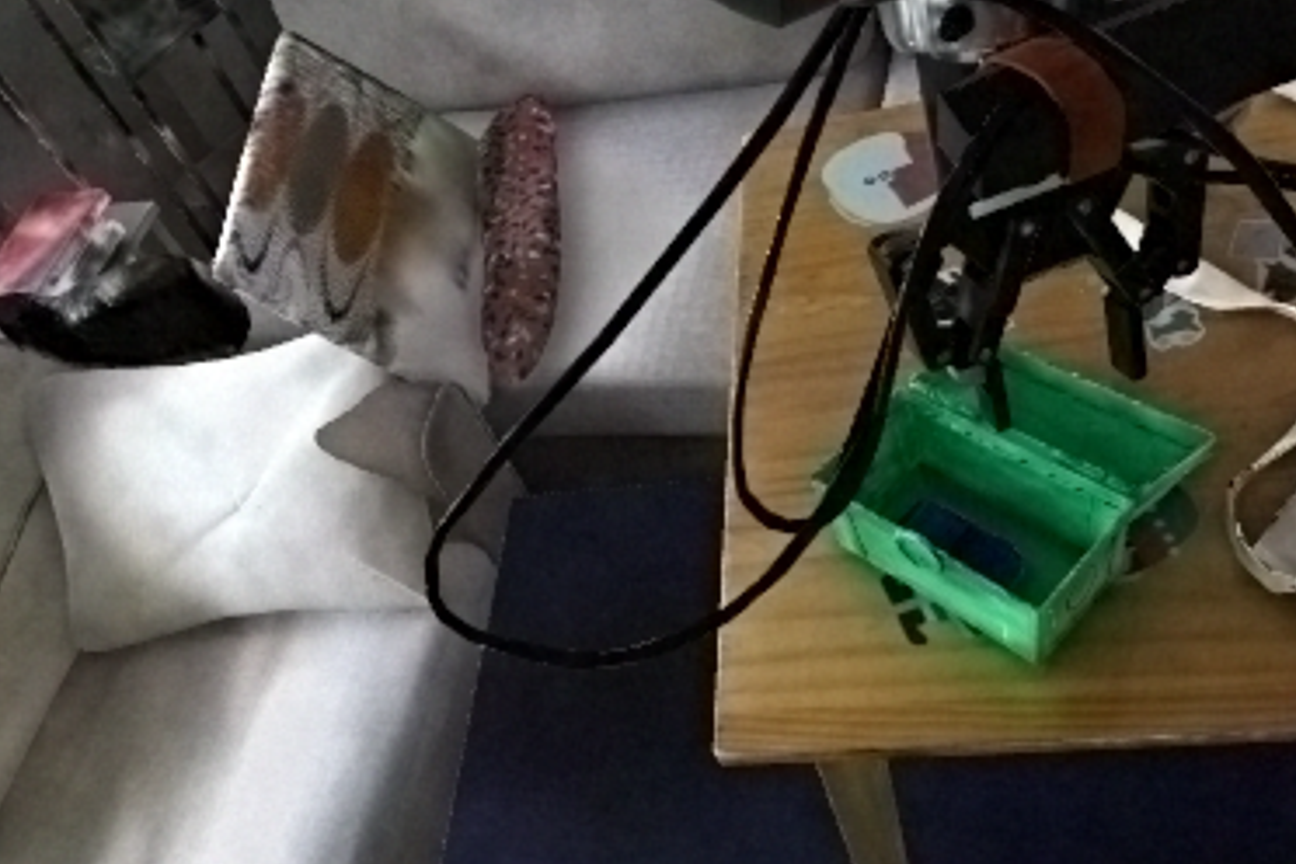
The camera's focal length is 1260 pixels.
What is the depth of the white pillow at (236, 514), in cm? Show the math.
Actual span ≈ 32.3 cm
Endpoints: (213, 362), (252, 612)
Apparent span = √((252 − 213)² + (612 − 362)²) = 253 px
Distance from the camera = focal length × actual span / apparent span = 1260 × 32.3 / 253 = 160.9 cm
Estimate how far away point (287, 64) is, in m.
1.67
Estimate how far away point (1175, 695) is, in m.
0.59
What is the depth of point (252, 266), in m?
1.39
